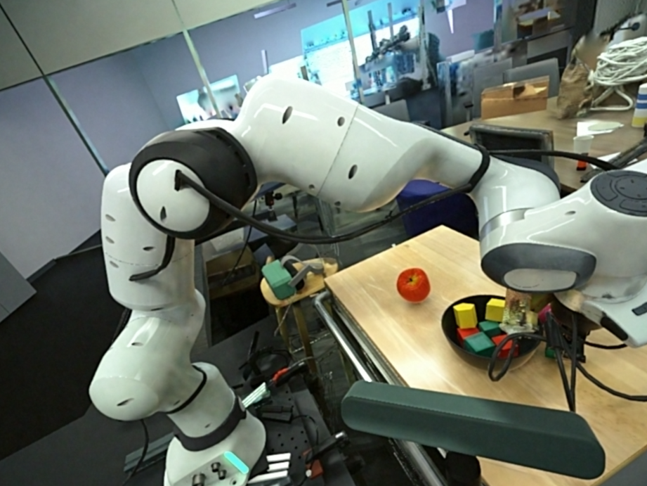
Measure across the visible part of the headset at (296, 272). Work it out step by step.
Physical size ≈ 12.4 cm
Opposite edges: (285, 256), (304, 284)
Size in the image = sqrt((304 - 285)^2 + (284 - 256)^2) = 34 px
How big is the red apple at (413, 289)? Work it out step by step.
Physical size ≈ 8.1 cm
Opposite edges: (413, 268), (413, 302)
Size in the image = 302 - 268 = 34 px
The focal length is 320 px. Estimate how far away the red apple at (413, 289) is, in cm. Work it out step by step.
Depth = focal length * physical size / size in the image = 320 * 8.1 / 34 = 76.2 cm
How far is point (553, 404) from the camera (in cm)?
51.0
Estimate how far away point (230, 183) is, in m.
0.29
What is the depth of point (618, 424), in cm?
46.4
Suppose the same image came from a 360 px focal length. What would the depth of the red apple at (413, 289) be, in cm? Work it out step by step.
Depth = focal length * physical size / size in the image = 360 * 8.1 / 34 = 85.8 cm
